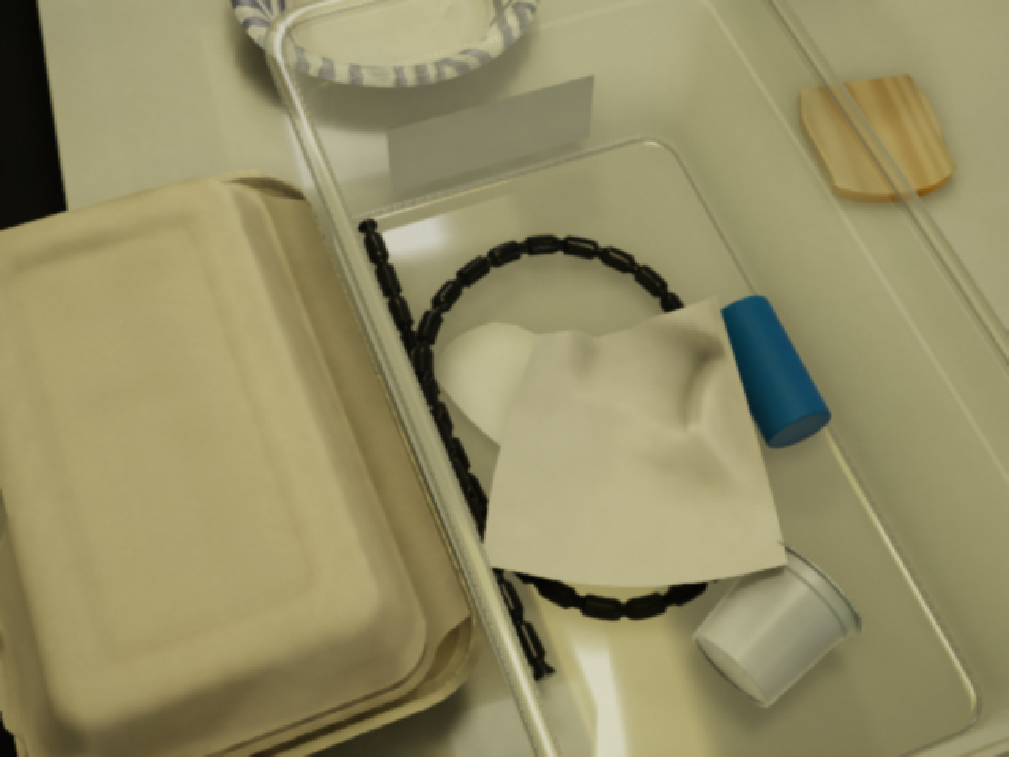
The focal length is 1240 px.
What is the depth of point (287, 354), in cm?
44.8
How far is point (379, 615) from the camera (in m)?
0.41
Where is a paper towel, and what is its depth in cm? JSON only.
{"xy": [584, 469], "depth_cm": 50.0}
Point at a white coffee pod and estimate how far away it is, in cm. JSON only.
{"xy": [757, 615], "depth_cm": 44.5}
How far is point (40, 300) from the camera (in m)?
0.45
